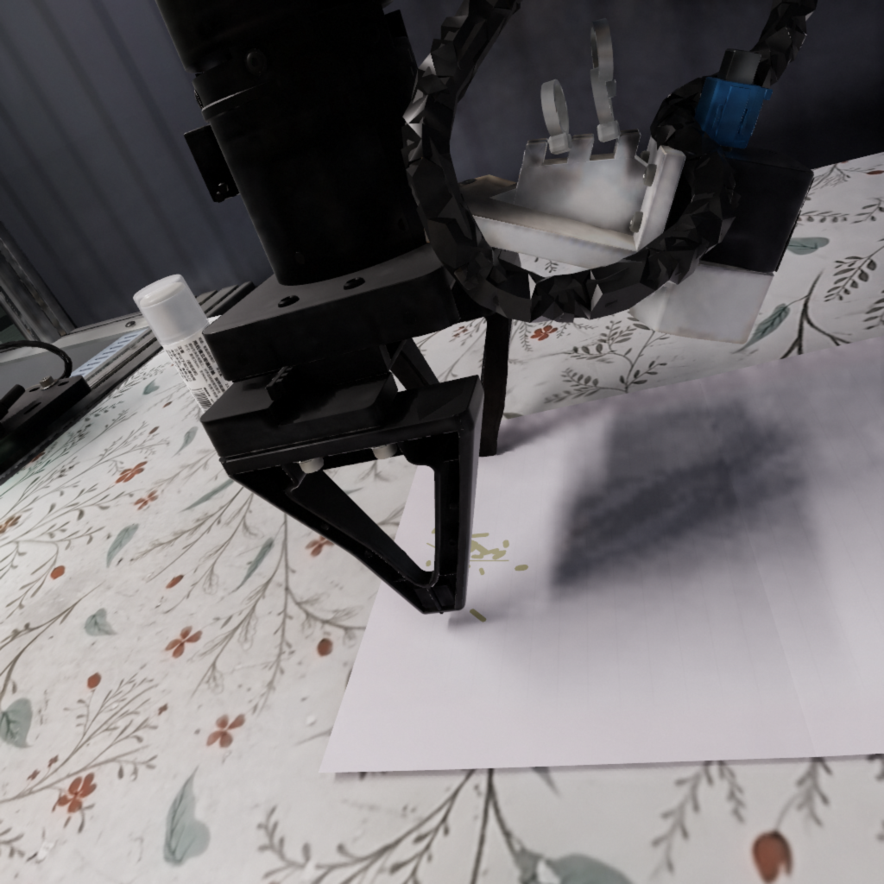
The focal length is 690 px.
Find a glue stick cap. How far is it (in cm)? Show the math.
Pixel: (171, 307)
Endpoints: (154, 282), (187, 337)
Apparent size = √((187 - 154)² + (337 - 282)²) = 64 px
Physical size ≈ 3.2 cm
Distance = focal length × physical size / apparent size = 690 × 3.2 / 64 = 34.5 cm
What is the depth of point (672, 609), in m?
0.190
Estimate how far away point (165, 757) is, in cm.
21.3
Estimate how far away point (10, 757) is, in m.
0.238
